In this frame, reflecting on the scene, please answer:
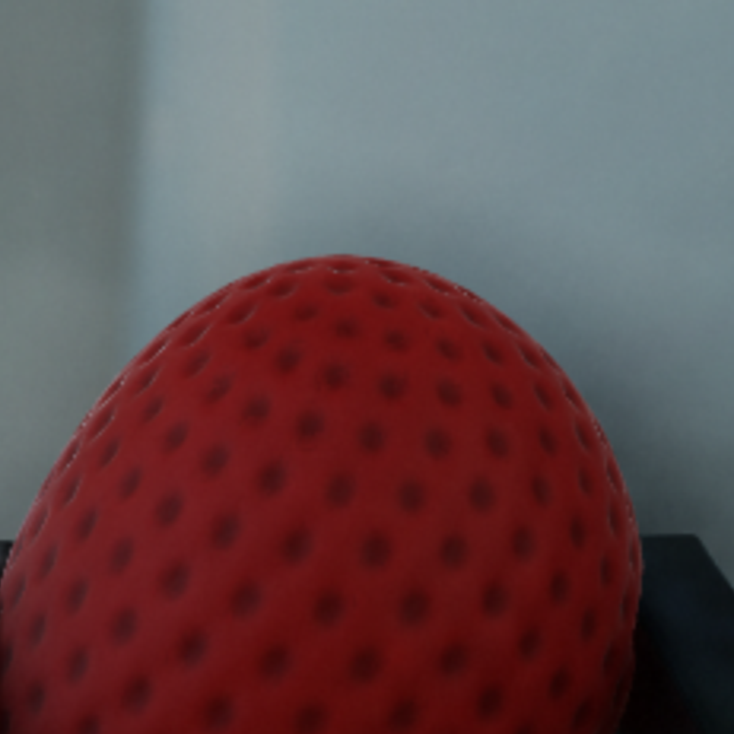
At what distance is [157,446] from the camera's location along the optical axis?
0.222 feet

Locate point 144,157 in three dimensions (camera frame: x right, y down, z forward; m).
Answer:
(-0.022, -0.020, 0.111)

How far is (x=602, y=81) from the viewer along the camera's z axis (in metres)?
0.092

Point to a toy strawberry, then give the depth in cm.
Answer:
[214, 687], 6.0 cm

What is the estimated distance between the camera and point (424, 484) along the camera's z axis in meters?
0.064

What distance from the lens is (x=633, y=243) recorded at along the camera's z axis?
94mm

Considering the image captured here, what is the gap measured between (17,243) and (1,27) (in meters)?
0.021

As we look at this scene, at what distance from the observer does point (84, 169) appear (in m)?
0.111

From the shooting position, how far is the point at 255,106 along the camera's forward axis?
0.105m

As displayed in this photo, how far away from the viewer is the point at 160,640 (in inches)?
2.43

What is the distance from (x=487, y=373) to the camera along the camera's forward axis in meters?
0.070

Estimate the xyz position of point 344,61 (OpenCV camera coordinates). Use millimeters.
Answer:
(-2, -27, 100)
